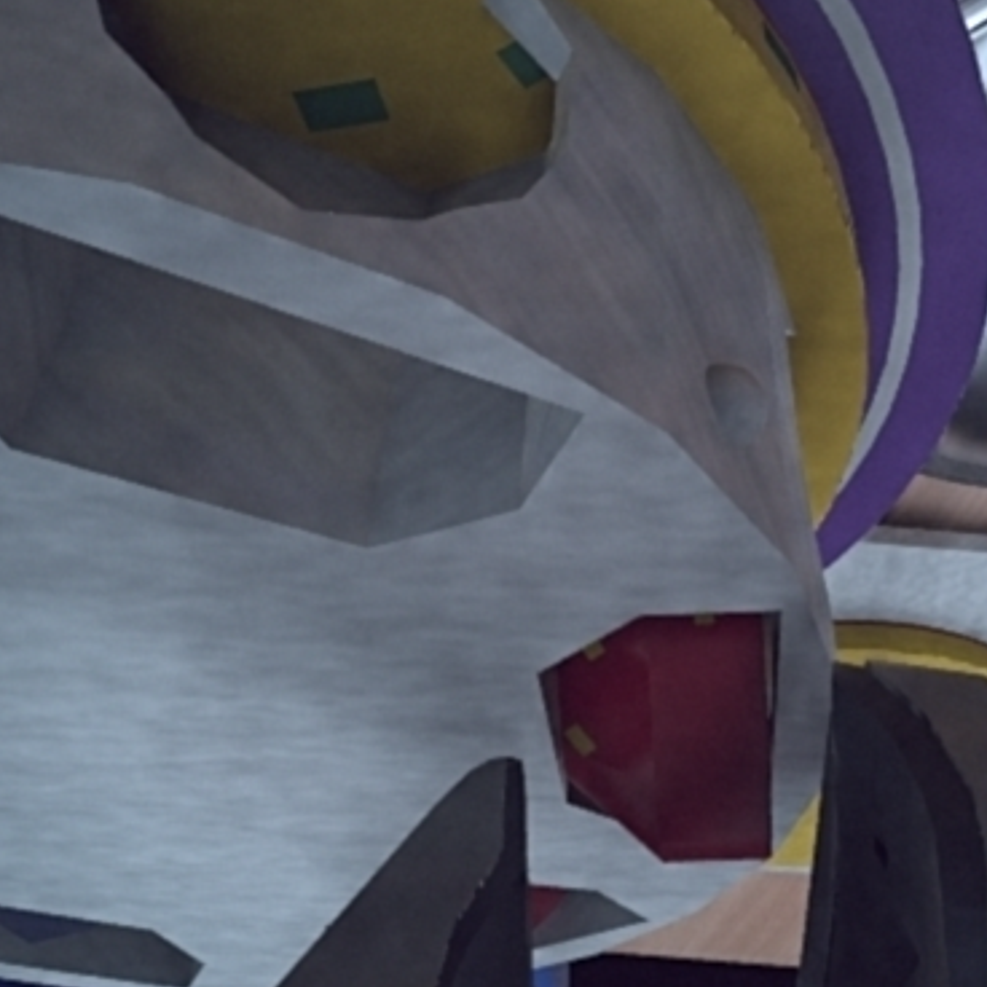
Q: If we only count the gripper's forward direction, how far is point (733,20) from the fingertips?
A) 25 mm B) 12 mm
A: A
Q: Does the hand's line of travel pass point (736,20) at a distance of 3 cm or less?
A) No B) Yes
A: A
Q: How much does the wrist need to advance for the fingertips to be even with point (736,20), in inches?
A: 1.0 in
